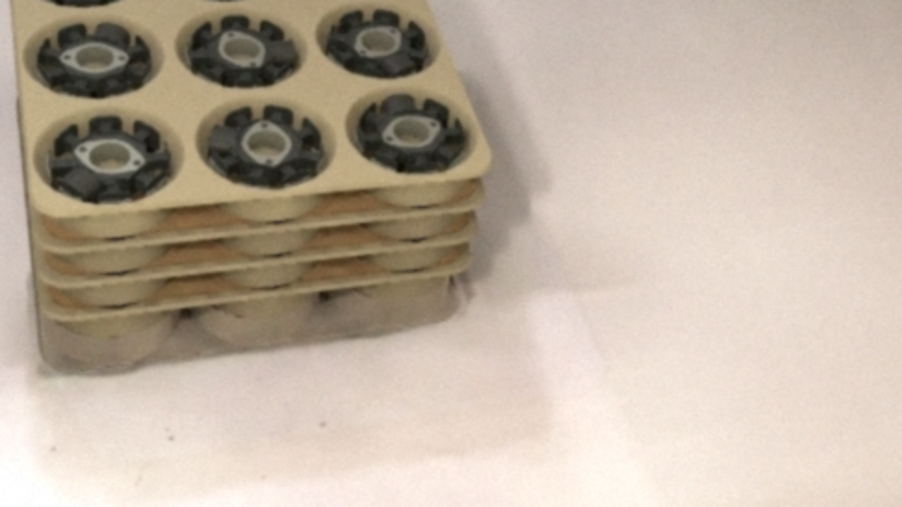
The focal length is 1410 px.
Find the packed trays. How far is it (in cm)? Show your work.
Position in the image: (242, 121)
Edges: (22, 139), (467, 97)
Apparent size = sqrt((467 - 22)**2 + (139 - 97)**2) = 447 px
True size ~ 34.0 cm
Distance from the camera = focal length * true size / apparent size = 1410 * 34.0 / 447 = 107.2 cm
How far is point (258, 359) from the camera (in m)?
1.14
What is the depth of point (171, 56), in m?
1.12
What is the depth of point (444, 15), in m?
1.53
